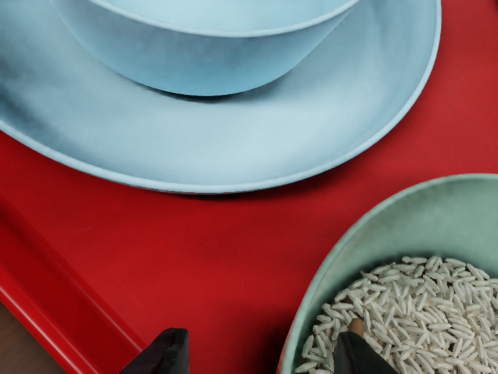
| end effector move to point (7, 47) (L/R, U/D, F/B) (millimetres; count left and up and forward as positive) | +84, +53, +83 |
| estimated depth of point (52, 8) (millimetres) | 159 |
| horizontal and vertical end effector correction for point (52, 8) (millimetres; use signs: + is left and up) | +74, +65 |
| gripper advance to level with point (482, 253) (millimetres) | 52 |
